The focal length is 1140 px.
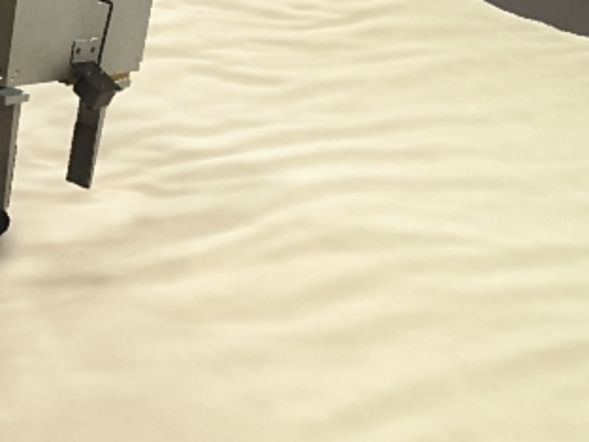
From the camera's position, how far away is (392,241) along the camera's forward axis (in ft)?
3.410

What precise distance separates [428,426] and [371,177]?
1.075ft

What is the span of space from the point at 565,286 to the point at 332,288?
214 mm

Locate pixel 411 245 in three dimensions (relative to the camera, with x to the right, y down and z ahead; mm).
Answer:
(105, 22, 1040)

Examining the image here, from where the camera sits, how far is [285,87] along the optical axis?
1.266 meters

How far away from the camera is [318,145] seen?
116.3 cm

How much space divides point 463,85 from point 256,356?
1.766 feet

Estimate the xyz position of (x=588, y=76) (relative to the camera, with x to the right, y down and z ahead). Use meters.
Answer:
(0.343, -0.169, 1.379)

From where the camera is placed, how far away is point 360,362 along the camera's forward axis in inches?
35.82

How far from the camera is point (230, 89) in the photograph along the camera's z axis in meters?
1.246

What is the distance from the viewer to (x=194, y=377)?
869mm

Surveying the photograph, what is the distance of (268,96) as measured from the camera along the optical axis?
124.5 centimetres

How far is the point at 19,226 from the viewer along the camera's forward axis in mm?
1005

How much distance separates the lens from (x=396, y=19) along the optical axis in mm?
1419

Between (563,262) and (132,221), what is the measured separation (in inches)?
15.61

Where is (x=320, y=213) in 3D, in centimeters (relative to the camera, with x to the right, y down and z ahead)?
(2.4, -0.7, 105.7)

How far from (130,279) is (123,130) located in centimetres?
24.8
